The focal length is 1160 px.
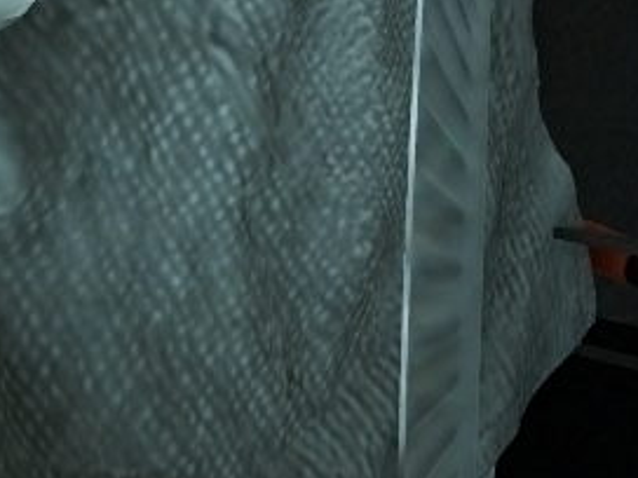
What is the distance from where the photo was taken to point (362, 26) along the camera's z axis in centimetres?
31.7

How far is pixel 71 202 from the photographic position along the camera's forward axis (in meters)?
0.26

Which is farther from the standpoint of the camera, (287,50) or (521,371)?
(521,371)

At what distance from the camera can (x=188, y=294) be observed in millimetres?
288

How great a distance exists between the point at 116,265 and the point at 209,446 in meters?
0.06

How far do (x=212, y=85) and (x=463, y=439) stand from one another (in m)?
0.13

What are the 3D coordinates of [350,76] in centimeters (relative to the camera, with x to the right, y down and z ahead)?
(0.9, -4.5, 32.0)

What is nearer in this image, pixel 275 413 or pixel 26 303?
pixel 26 303

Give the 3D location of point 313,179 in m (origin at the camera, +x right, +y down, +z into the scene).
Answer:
(-0.001, -0.016, 0.319)

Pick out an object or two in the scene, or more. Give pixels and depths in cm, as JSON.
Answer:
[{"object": "white paper plate", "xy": [465, 38], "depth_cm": 18.2}]

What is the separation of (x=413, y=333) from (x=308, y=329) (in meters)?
0.18

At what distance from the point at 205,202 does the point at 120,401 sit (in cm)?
5.2

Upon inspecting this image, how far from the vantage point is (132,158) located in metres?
0.27

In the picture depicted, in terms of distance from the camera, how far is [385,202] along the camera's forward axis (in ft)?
1.11

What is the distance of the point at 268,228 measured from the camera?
0.31 m

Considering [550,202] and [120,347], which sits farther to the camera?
[550,202]

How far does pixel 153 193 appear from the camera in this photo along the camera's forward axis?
0.28 meters

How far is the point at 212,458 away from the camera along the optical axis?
300 millimetres
